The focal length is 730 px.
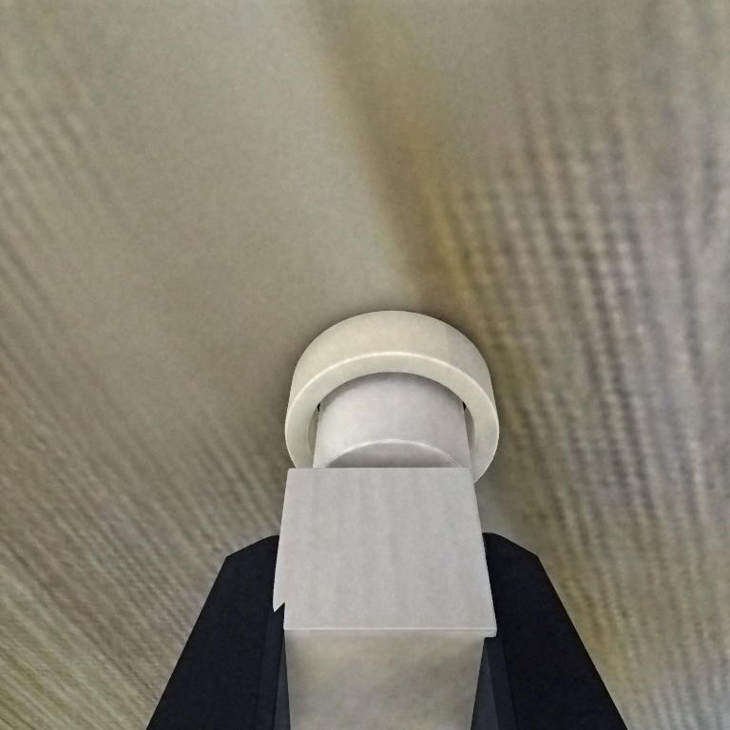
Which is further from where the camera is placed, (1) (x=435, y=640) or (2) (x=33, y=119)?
(2) (x=33, y=119)

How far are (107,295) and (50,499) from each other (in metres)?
0.063

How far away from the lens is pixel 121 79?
0.117 meters

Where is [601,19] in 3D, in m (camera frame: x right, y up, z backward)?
(0.036, 0.053, -0.111)

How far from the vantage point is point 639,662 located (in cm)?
21.0

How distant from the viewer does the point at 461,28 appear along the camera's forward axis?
4.40 inches

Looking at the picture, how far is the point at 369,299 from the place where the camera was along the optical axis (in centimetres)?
14.1

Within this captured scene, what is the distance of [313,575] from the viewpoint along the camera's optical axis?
3.90 inches

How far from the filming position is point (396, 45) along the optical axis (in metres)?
0.113

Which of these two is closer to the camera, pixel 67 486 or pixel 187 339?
pixel 187 339

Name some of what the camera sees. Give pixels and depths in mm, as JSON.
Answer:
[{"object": "light wooden cube", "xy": [407, 567], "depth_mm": 100}, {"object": "light wooden ring", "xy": [364, 348], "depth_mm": 132}]

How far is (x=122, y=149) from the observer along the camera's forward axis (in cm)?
12.4

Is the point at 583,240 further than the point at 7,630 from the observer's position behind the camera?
No

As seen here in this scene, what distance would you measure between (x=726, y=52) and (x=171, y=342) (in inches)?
4.36

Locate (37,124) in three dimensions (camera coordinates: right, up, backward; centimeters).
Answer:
(-5.5, 4.0, -12.2)

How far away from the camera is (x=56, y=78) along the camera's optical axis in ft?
0.386

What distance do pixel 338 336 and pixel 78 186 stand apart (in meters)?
0.054

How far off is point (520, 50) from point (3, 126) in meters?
0.086
